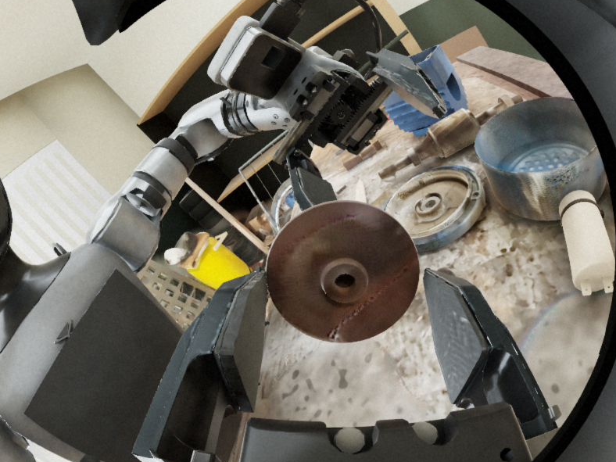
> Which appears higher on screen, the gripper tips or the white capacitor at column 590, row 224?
The white capacitor at column 590, row 224.
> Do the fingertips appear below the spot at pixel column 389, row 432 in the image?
No.
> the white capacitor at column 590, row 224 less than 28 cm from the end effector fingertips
Yes.
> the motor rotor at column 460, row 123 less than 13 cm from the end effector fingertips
No.
